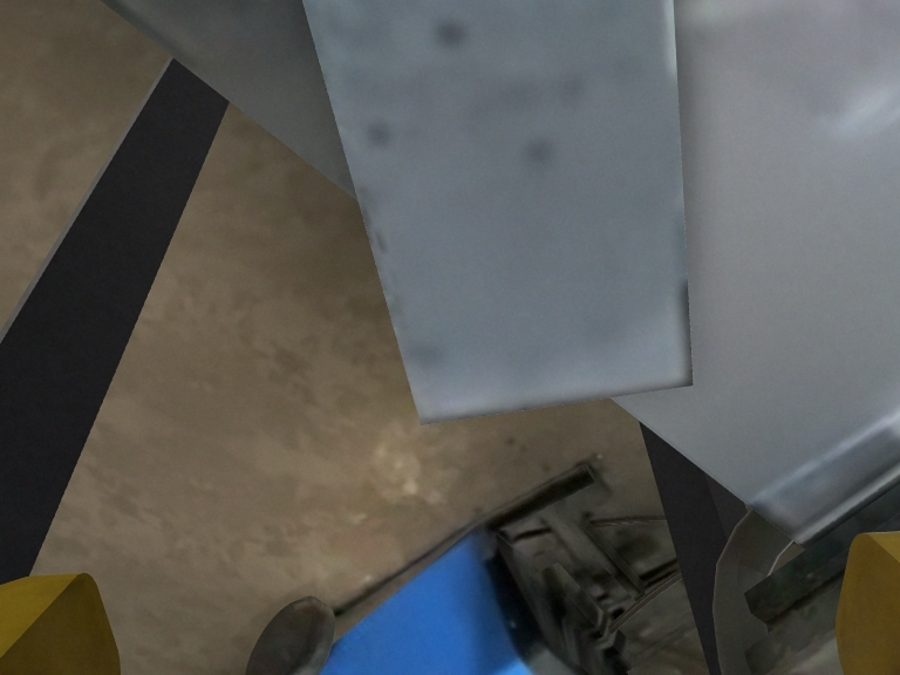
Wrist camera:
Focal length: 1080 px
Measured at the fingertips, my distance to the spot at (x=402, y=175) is 0.057 m.
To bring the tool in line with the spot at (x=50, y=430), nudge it left.
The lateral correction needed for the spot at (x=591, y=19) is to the right.
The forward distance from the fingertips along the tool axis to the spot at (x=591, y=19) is 0.055 m.
